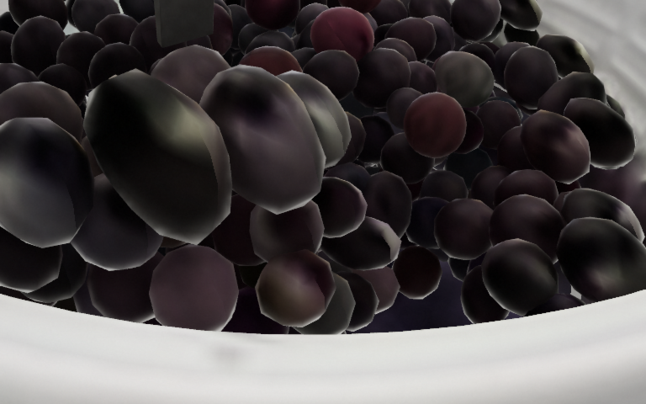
depth margin the spot at pixel 27,11 over the grape at pixel 148,135: 21 centimetres
the spot at pixel 144,94 camera depth: 14 centimetres
the spot at pixel 619,191 vs the spot at pixel 294,352 nearer: the spot at pixel 294,352
